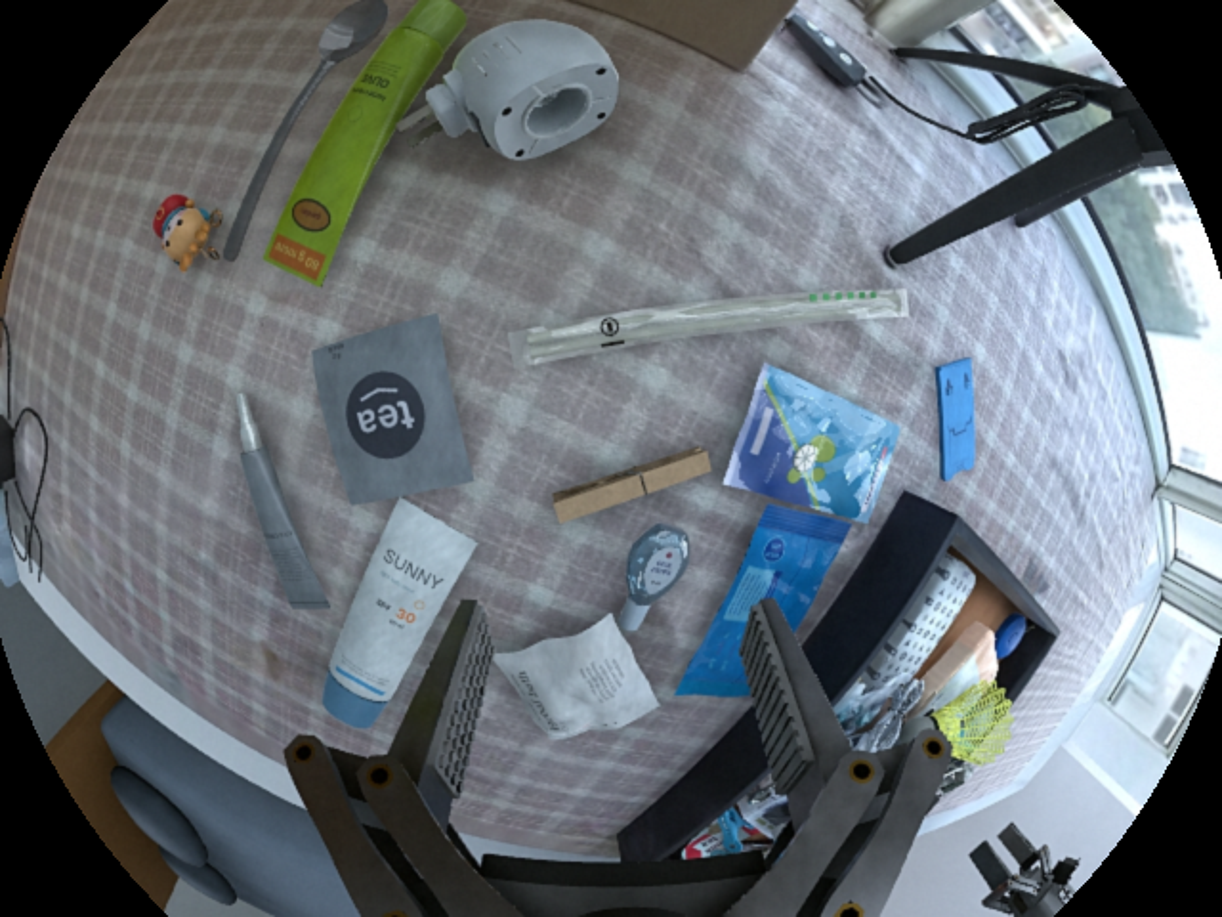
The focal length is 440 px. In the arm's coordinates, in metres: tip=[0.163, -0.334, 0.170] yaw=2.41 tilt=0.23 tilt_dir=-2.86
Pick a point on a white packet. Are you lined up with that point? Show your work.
White packet: at (566, 677)
Where the gripper would land: (596, 522)
Gap right in the picture ≈ -0.018 m
Gap up in the picture ≈ -0.073 m
Picture right, in the arm's axes = (cos(yaw), sin(yaw)) = (cos(2.41), sin(2.41)) = (-0.744, 0.668)
Picture up, in the arm's axes = (-sin(yaw), cos(yaw)) = (-0.668, -0.744)
Move = gap right × picture right + gap up × picture up = -0.018 × (-0.744, 0.668) + (-0.073) × (-0.668, -0.744) = (0.062, 0.042) m
Target = tip + move = (0.163, -0.334) + (0.062, 0.042) = (0.225, -0.292) m
Distance to move = √(0.062² + 0.042²) = 0.075 m
Lined up (within 0.02 m)? 0.075 ≥ 0.02, so no
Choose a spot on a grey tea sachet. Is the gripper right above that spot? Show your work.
Grey tea sachet: at (403, 425)
Where the gripper would land: (596, 522)
Gap right in the picture ≈ -0.086 m
Gap up in the picture ≈ 0.051 m
Picture right, in the arm's axes = (cos(yaw), sin(yaw)) = (cos(2.41), sin(2.41)) = (-0.744, 0.668)
Picture up, in the arm's axes = (-sin(yaw), cos(yaw)) = (-0.668, -0.744)
Move = gap right × picture right + gap up × picture up = -0.086 × (-0.744, 0.668) + 0.051 × (-0.668, -0.744) = (0.030, -0.095) m
Target = tip + move = (0.163, -0.334) + (0.030, -0.095) = (0.193, -0.429) m
Distance to move = √(0.030² + (-0.095)²) = 0.100 m
Lined up (within 0.02 m)? 0.100 ≥ 0.02, so no
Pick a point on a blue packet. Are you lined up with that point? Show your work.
Blue packet: at (787, 430)
Where the gripper would land: (596, 522)
Gap right in the picture ≈ 0.091 m
Gap up in the picture ≈ 0.045 m
Picture right, in the arm's axes = (cos(yaw), sin(yaw)) = (cos(2.41), sin(2.41)) = (-0.744, 0.668)
Picture up, in the arm's axes = (-sin(yaw), cos(yaw)) = (-0.668, -0.744)
Move = gap right × picture right + gap up × picture up = 0.091 × (-0.744, 0.668) + 0.045 × (-0.668, -0.744) = (-0.098, 0.027) m
Target = tip + move = (0.163, -0.334) + (-0.098, 0.027) = (0.065, -0.307) m
Distance to move = √((-0.098)² + 0.027²) = 0.102 m
Lined up (within 0.02 m)? 0.102 ≥ 0.02, so no
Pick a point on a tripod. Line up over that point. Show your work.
Tripod: at (1007, 199)
Where the gripper would land: (596, 522)
Gap right in the picture ≈ 0.188 m
Gap up in the picture ≈ 0.171 m
Picture right, in the arm's axes = (cos(yaw), sin(yaw)) = (cos(2.41), sin(2.41)) = (-0.744, 0.668)
Picture up, in the arm's axes = (-sin(yaw), cos(yaw)) = (-0.668, -0.744)
Move = gap right × picture right + gap up × picture up = 0.188 × (-0.744, 0.668) + 0.171 × (-0.668, -0.744) = (-0.254, -0.002) m
Target = tip + move = (0.163, -0.334) + (-0.254, -0.002) = (-0.091, -0.336) m
Distance to move = √((-0.254)² + (-0.002)²) = 0.254 m
Lined up before the move (within 0.02 m)? 0.254 ≥ 0.02, so no
